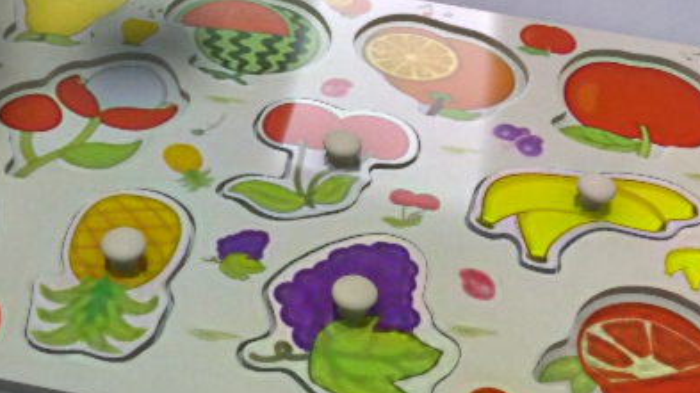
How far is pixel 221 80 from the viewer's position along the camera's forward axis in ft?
1.250

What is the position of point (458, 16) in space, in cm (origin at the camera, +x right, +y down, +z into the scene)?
(4.4, -7.3, 43.0)

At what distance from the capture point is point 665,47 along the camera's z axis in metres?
0.431

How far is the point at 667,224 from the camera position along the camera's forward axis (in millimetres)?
350

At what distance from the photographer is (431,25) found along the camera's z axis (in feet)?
1.409

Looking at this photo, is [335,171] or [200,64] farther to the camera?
[200,64]

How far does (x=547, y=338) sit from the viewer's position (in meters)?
0.308

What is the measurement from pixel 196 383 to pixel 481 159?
0.136 m

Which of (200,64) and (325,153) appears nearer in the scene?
(325,153)

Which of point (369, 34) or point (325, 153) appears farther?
point (369, 34)

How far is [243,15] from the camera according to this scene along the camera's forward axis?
42.0 centimetres

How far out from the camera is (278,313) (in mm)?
303

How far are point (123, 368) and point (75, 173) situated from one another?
0.081 metres

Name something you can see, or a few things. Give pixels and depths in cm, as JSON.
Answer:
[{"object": "fruit puzzle board", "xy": [50, 127], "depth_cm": 35.7}]

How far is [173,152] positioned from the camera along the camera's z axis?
35.0cm

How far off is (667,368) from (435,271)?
72mm

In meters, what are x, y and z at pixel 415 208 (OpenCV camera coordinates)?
(0.021, 0.004, 0.343)

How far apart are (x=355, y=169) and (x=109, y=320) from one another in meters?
0.101
